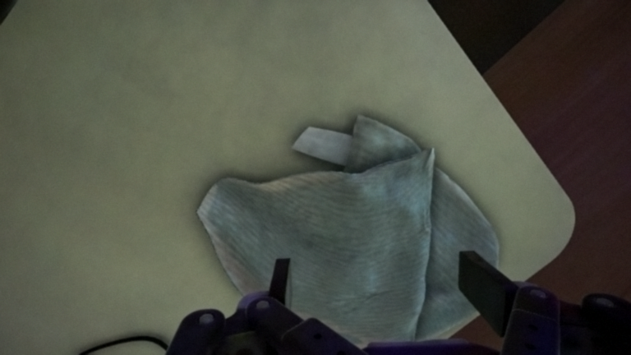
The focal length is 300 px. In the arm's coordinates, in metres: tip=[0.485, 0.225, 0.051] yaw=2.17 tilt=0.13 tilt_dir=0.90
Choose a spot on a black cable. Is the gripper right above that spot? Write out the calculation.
Black cable: at (109, 343)
Spot straight below the gripper: (350, 215)
Error right in the picture ≈ -0.220 m
Error up in the picture ≈ -0.129 m
Picture right, in the arm's axes = (cos(yaw), sin(yaw)) = (cos(2.17), sin(2.17)) = (-0.564, 0.826)
Picture up, in the arm's axes = (-sin(yaw), cos(yaw)) = (-0.826, -0.564)
Move = error right * picture right + error up * picture up = -0.220 * (-0.564, 0.826) + (-0.129) * (-0.826, -0.564) = (0.231, -0.109) m
New position = tip + move = (0.485, 0.225) + (0.231, -0.109) = (0.716, 0.116) m
Length of the move = sqrt(0.231^2 + (-0.109)^2) = 0.255 m
Lined up (within 0.02 m)? 0.255 >= 0.02, so no
